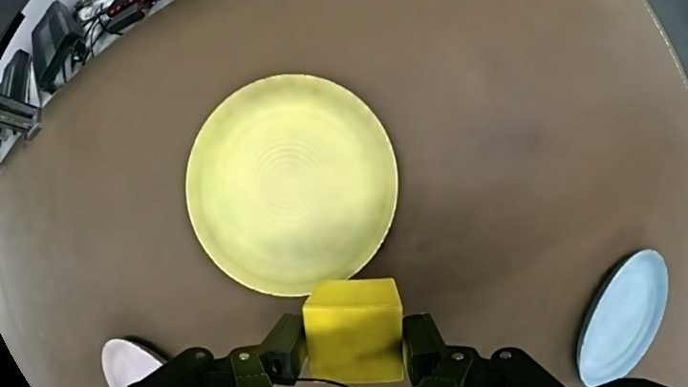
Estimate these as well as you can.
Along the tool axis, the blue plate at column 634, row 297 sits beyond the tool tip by three inches.
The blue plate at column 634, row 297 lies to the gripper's right.
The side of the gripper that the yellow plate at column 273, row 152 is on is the left.
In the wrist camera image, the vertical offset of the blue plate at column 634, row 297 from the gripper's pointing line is three inches down.
